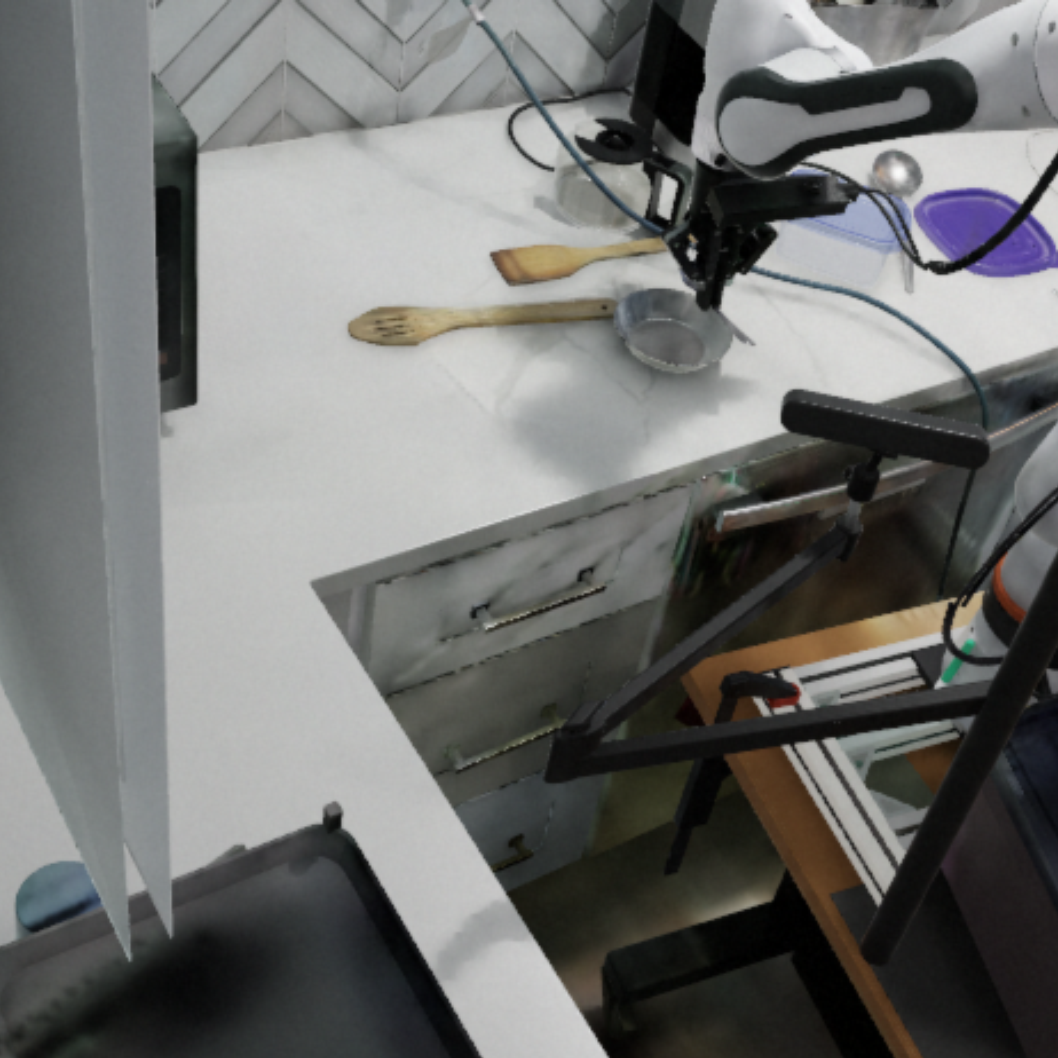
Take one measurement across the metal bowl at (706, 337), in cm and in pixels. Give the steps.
Real span ≈ 11.5 cm
Edges: (634, 292), (706, 363)
Span in the image = √((706 − 634)² + (363 − 292)²) = 101 px
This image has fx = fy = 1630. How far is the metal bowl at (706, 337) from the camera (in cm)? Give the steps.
Distance = focal length × real span / span in the image = 1630 × 11.5 / 101 = 185.6 cm
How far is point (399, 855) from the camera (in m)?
1.29
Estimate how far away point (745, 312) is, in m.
1.87
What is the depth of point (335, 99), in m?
1.91
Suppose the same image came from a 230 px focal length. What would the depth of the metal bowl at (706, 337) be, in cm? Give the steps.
Distance = focal length × real span / span in the image = 230 × 11.5 / 101 = 26.2 cm
